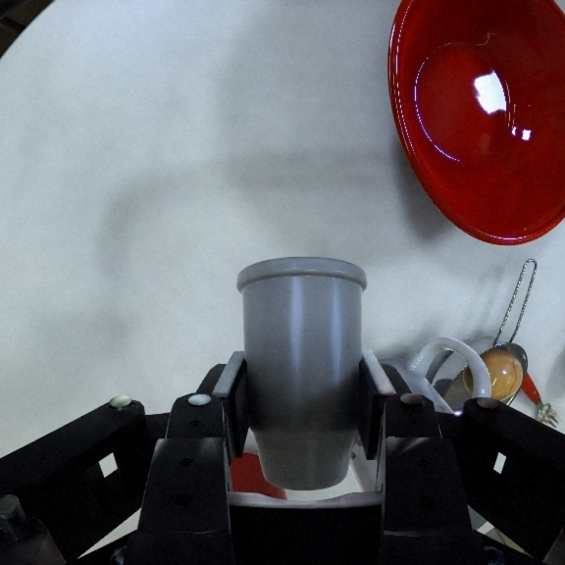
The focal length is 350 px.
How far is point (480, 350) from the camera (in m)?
0.245
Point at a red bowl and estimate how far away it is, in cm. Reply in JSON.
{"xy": [463, 112], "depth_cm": 18.9}
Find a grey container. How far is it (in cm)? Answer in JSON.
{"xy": [306, 296], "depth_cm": 10.1}
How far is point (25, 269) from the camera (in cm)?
17.1
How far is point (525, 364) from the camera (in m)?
0.259
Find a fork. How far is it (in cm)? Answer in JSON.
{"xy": [534, 394], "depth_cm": 30.8}
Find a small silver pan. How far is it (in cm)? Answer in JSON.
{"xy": [479, 347], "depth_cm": 24.9}
